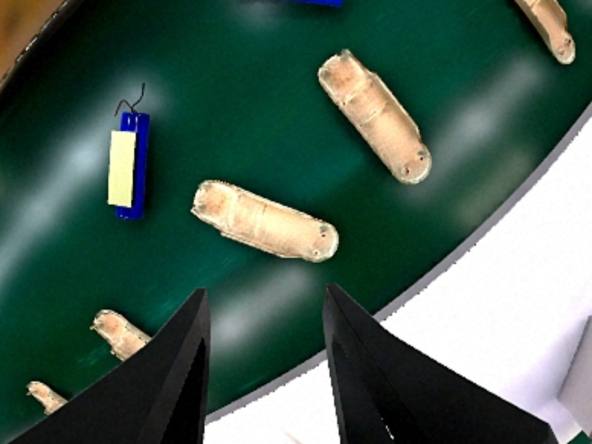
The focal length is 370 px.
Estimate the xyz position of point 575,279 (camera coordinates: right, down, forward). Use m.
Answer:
(0.224, 0.054, 0.232)

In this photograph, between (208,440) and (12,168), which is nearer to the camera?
(12,168)

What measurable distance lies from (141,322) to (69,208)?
100 millimetres

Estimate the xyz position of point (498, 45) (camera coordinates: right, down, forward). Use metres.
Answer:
(0.144, -0.115, 0.205)

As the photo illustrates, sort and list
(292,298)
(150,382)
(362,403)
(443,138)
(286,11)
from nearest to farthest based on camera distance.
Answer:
(150,382) → (362,403) → (286,11) → (443,138) → (292,298)

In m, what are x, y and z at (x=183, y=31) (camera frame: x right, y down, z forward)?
(-0.070, -0.120, 0.201)

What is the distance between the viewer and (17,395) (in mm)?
275

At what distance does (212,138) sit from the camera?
21.8 cm

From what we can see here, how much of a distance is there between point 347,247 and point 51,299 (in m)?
0.234

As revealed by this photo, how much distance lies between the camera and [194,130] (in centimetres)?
21.6

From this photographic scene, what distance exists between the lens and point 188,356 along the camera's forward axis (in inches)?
2.99

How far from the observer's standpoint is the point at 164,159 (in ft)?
0.723

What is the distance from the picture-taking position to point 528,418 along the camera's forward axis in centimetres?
4.3

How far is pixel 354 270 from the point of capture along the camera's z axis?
239 mm

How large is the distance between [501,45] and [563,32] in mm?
65

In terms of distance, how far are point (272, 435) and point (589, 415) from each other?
267mm

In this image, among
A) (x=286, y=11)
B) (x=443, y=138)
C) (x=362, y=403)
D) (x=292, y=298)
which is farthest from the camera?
(x=292, y=298)

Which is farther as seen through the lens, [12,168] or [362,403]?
[12,168]

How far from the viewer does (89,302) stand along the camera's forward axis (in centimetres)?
24.5

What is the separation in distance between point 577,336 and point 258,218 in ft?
0.958

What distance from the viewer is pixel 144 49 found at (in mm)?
203

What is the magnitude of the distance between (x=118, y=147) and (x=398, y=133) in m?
0.171

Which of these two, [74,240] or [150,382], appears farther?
[74,240]
